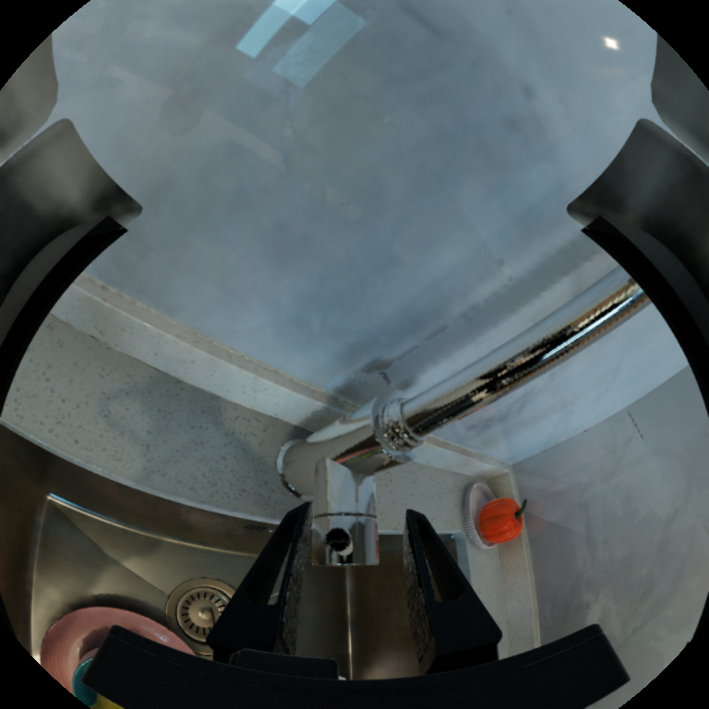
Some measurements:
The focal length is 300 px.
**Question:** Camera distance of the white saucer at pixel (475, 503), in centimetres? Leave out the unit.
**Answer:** 37.9

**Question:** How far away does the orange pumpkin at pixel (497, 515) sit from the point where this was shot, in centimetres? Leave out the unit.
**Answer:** 33.4

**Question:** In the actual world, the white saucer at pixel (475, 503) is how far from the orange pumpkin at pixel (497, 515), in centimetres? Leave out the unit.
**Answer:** 4.7

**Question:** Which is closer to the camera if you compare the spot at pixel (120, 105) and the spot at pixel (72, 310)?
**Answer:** spot at pixel (120, 105)

